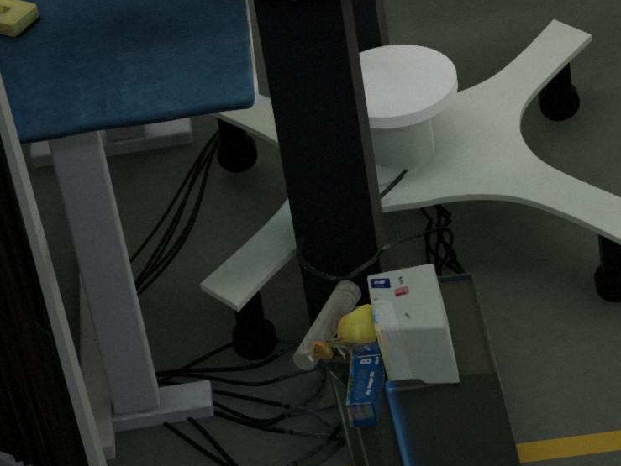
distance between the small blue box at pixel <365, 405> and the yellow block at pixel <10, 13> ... 0.85 meters
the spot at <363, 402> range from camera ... 3.78 meters
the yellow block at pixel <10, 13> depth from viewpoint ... 3.84 meters
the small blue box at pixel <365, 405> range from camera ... 3.78 meters
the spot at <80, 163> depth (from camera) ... 3.80 meters
